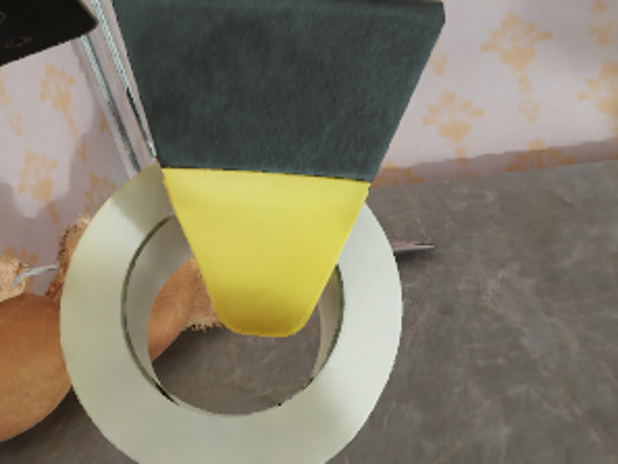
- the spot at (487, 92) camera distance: 680 mm
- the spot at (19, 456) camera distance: 479 mm
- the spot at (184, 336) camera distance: 550 mm
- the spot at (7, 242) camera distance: 649 mm
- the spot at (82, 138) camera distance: 754 mm
